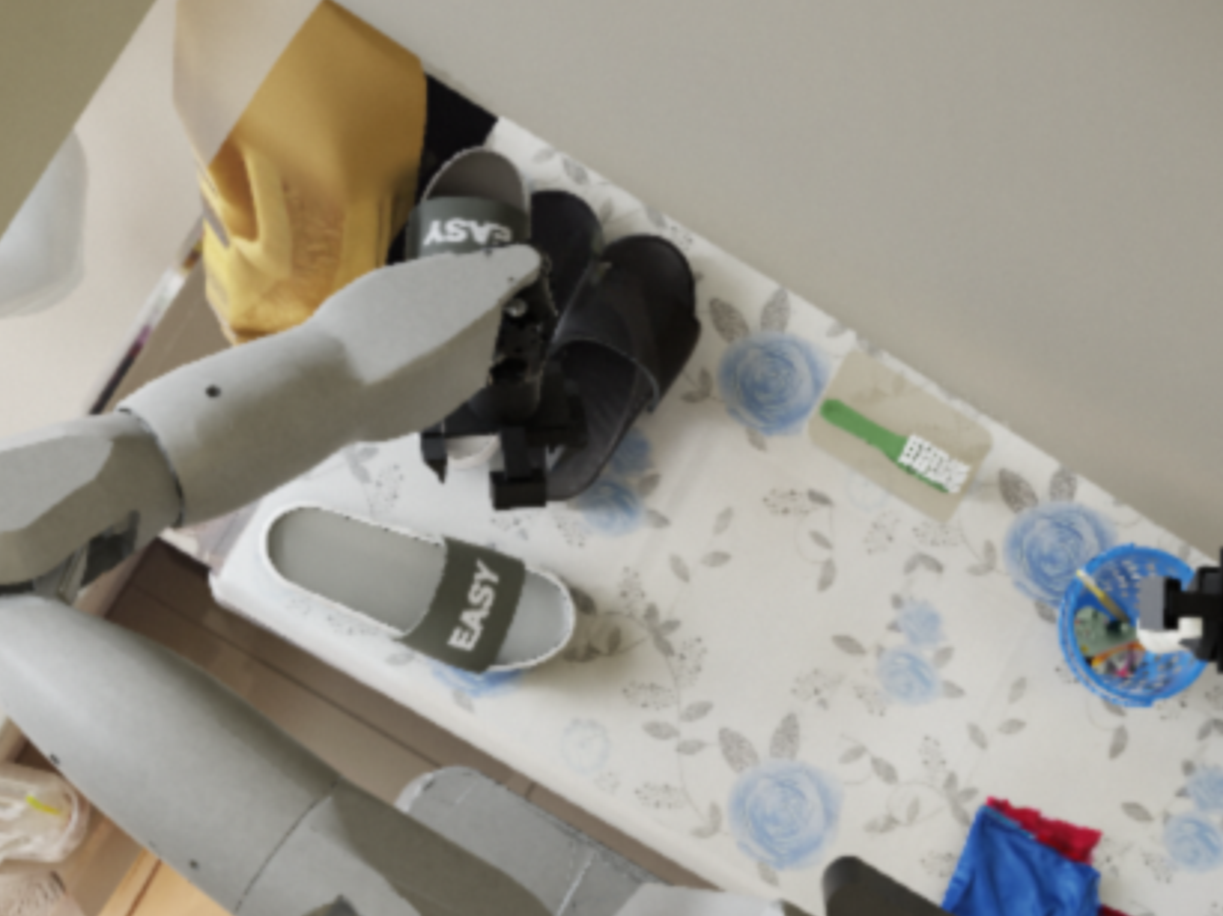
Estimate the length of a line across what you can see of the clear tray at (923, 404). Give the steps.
Actual span ≈ 17.6 cm
Edges: (826, 382), (987, 481)
Span in the image = √((987 - 826)² + (481 - 382)²) = 189 px
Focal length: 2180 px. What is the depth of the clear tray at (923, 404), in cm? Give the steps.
Distance from the camera = focal length · actual span / span in the image = 2180 · 17.6 / 189 = 203.0 cm
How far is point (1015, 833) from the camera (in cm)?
201.8
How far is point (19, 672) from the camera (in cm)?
137.0
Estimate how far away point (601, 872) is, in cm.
220.8
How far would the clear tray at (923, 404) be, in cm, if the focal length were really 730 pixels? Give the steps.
Distance from the camera = focal length · actual span / span in the image = 730 · 17.6 / 189 = 68.0 cm
